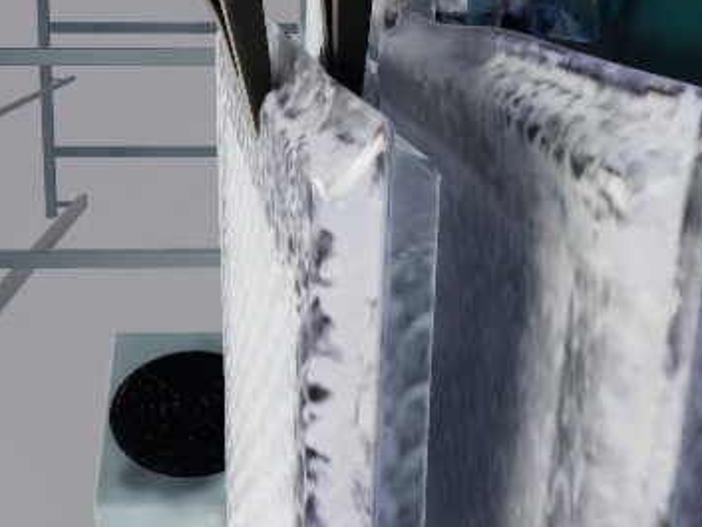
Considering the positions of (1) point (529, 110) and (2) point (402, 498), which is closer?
(2) point (402, 498)

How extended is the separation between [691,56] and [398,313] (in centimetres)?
18.1

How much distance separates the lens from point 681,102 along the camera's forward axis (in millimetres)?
171

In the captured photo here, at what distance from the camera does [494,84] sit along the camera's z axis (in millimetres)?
256

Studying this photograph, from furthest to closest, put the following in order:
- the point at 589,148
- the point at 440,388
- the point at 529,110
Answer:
the point at 440,388
the point at 529,110
the point at 589,148

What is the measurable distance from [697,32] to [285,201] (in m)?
0.16

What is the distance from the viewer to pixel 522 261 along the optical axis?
21.9 centimetres

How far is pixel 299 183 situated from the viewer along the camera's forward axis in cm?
20.9

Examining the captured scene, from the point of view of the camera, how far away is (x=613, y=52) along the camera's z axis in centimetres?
41.8

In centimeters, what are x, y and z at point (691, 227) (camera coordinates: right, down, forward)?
(4.3, -0.5, 16.6)

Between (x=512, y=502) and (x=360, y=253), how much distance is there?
0.06m

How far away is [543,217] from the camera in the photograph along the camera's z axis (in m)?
0.21

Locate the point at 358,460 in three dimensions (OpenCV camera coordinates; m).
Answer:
(0.001, 0.029, 0.194)

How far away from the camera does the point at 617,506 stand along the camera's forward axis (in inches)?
6.98

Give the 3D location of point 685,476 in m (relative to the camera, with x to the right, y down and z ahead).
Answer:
(0.045, 0.028, 0.176)

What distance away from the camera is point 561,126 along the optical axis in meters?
0.20

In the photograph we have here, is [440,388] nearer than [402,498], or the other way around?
[402,498]

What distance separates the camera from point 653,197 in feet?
0.56

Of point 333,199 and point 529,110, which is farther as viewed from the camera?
point 529,110

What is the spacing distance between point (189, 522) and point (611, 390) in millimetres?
656

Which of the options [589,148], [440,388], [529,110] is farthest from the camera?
[440,388]

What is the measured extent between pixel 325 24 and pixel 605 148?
0.12m
